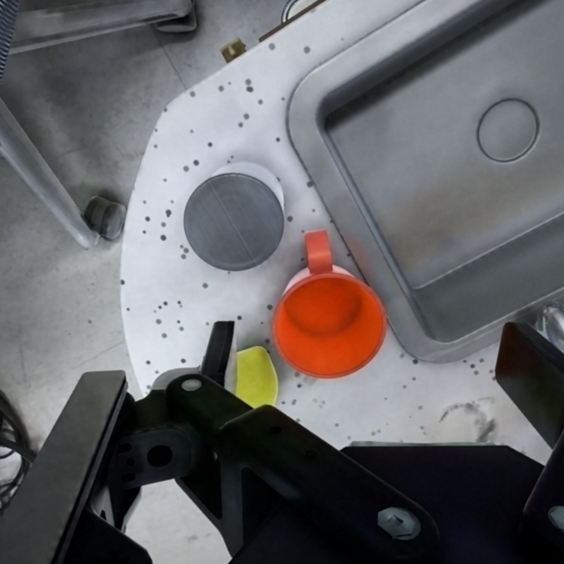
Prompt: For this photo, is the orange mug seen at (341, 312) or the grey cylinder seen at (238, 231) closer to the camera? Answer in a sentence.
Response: It looks like the grey cylinder is nearer.

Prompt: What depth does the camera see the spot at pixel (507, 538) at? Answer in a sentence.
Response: The camera is 0.07 m from the spot at pixel (507, 538).

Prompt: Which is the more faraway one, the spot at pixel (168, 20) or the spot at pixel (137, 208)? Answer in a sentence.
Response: It's the spot at pixel (168, 20).

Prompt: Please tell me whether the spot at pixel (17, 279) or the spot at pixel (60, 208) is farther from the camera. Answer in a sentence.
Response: The spot at pixel (17, 279) is further away.

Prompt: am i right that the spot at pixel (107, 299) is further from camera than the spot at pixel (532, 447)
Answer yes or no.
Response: Yes.

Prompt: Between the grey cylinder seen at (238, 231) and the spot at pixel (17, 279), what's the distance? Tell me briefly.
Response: Around 0.81 m, point to point.

